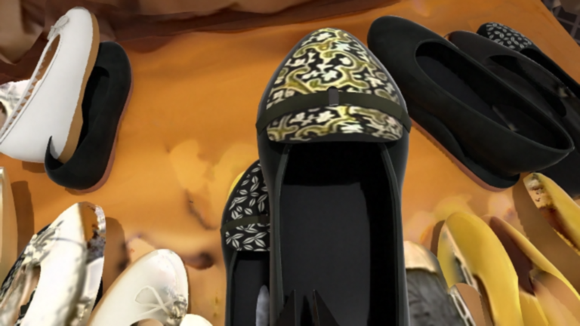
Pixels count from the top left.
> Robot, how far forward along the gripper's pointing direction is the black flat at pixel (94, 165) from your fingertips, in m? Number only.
0.232
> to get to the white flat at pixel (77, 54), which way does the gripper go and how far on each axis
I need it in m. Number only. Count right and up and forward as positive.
[-0.267, +0.110, +0.308]
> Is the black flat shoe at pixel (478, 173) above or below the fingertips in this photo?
Above.
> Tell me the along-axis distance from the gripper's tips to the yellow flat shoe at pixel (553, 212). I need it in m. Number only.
0.183
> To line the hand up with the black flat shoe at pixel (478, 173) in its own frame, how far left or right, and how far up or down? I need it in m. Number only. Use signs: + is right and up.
[+0.212, -0.023]
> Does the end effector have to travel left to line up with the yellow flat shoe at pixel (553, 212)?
No.
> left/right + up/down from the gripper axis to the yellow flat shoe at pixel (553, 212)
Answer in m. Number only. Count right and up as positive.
[+0.258, -0.044]
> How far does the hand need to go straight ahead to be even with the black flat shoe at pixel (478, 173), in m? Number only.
0.245
